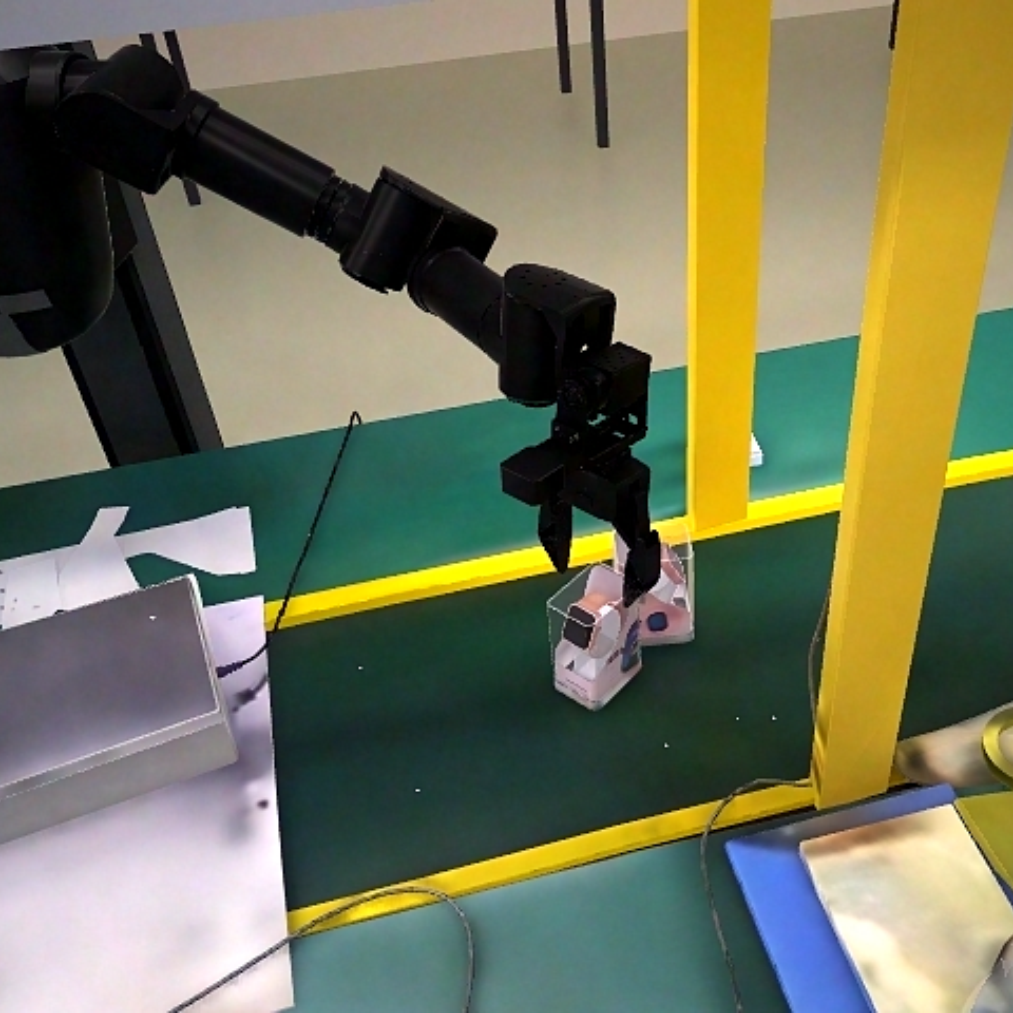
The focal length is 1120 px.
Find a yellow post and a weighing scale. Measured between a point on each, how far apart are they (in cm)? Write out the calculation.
Yellow post: at (731, 205), depth: about 118.1 cm
Weighing scale: at (79, 703), depth: about 112.6 cm
Offset in the image plane: about 83.8 cm
Depth offset = 118.1 - 112.6 = 5.5 cm
Distance = sqrt(offset in the image plane^2 + depth offset^2) = sqrt(83.8^2 + 5.5^2) = 84.0 cm
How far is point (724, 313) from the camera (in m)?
1.262
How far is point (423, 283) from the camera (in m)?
1.194
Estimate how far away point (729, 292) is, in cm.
124.6
